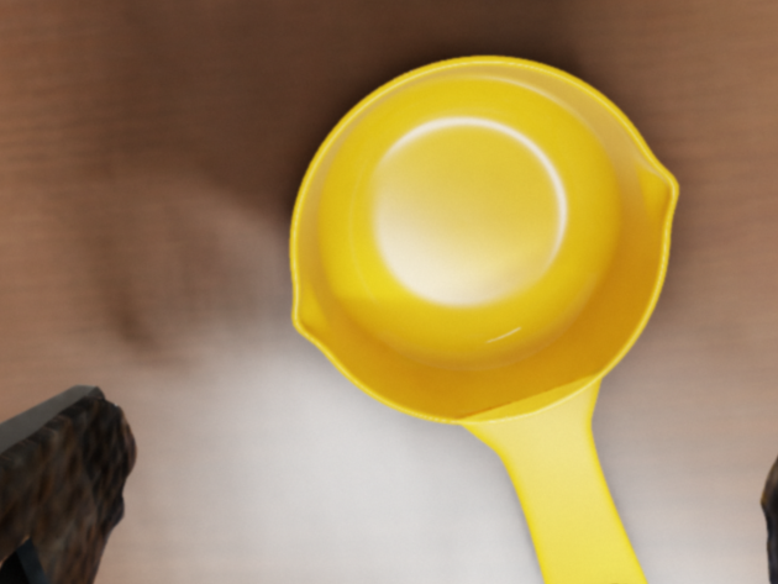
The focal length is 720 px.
[request] Is the target, point [668, 294], left or right of where the fingers are?
[reply] right
[request] Is the yellow scoop at [443, 251] less than 30 millimetres from the gripper's fingertips? Return a boolean.
[reply] false
[request] How far ahead along the tool axis is point [668, 294] from the TCP? I need it in millimetres.
[reply] 62
